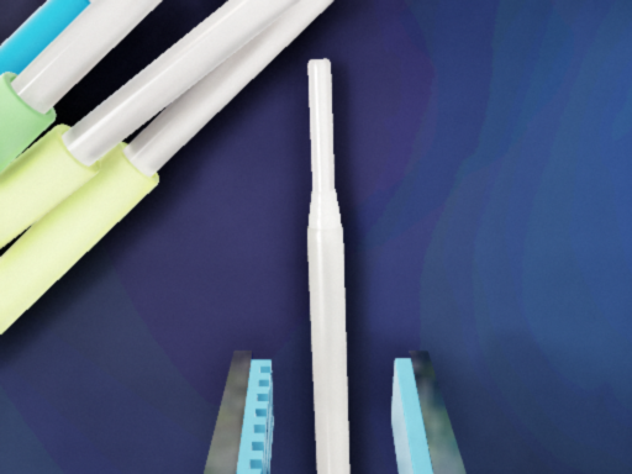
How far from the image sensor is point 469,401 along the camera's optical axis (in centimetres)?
17.0

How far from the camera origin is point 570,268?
0.162 meters

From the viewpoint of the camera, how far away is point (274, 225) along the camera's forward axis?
0.159 meters

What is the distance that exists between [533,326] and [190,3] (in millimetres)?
106

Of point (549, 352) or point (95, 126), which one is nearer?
point (95, 126)

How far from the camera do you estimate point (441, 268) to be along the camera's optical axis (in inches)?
6.36

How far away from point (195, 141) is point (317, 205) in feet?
0.100

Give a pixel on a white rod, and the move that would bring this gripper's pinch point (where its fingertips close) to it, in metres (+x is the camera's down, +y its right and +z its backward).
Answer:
(327,404), offset (0.008, 0.000, -0.021)

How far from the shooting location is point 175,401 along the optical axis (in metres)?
0.170

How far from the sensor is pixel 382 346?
0.166 m

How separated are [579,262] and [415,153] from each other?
0.046 metres

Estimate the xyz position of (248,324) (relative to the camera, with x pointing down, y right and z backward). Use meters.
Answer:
(0.020, -0.016, -0.165)

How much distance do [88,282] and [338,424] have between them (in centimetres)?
6.7

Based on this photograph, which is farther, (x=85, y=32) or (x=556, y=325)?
(x=556, y=325)

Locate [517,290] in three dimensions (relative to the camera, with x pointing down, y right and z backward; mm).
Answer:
(12, 47, -163)

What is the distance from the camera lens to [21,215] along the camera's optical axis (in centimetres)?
14.0

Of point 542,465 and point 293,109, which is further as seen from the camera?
point 542,465

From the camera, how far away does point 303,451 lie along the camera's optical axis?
17.4 centimetres
